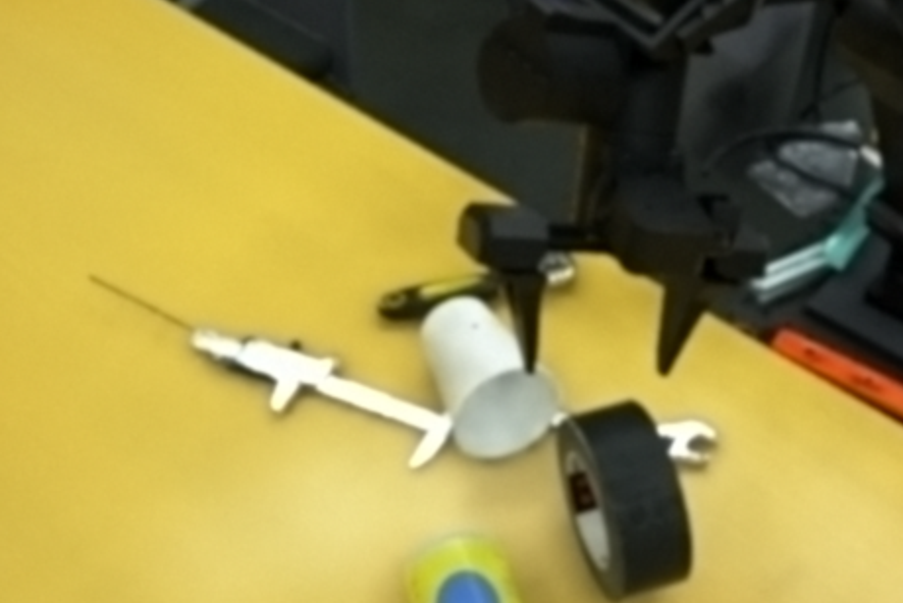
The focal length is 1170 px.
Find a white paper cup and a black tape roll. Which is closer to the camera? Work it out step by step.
White paper cup: pixel (483, 425), depth ≈ 89.6 cm
Black tape roll: pixel (638, 513), depth ≈ 71.7 cm
Depths: 71.7 < 89.6
Answer: black tape roll
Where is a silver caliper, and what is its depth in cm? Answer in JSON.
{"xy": [318, 372], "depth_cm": 92.2}
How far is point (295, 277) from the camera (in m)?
1.010
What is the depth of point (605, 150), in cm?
67.4
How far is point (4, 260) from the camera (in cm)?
102.3
